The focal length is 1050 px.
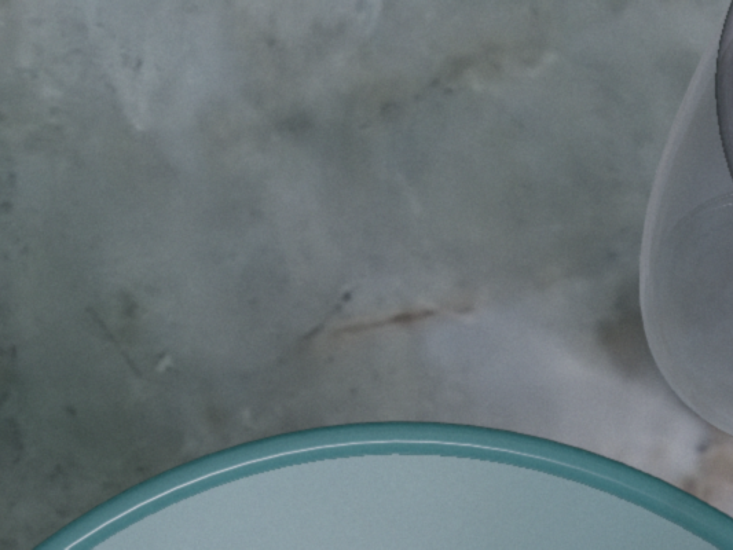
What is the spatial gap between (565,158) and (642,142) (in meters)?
0.016

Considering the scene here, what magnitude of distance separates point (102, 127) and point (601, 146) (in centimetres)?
9.8

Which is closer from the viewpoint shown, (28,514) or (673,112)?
(28,514)

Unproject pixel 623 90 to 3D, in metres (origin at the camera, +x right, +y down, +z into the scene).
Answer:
(0.051, -0.037, 0.211)

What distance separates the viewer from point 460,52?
0.213m

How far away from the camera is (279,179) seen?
203 millimetres

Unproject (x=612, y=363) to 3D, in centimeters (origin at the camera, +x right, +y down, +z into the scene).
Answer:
(4.5, 1.6, 19.2)

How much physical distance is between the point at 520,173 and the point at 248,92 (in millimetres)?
56

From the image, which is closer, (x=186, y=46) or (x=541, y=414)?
(x=541, y=414)

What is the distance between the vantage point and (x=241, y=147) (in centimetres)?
20.5

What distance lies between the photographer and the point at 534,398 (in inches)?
7.47

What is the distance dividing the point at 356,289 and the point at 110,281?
0.046 meters

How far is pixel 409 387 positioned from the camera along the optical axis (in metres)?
0.190

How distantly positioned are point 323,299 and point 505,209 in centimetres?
3.9

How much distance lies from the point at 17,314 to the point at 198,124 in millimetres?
50

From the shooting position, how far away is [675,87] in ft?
0.693

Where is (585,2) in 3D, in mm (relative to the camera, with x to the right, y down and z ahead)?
(45, -56, 217)

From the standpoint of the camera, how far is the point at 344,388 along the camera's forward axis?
7.46 inches

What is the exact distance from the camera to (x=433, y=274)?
19.7 cm

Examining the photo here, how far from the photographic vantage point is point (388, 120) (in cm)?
20.7

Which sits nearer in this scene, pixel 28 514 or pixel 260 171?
pixel 28 514
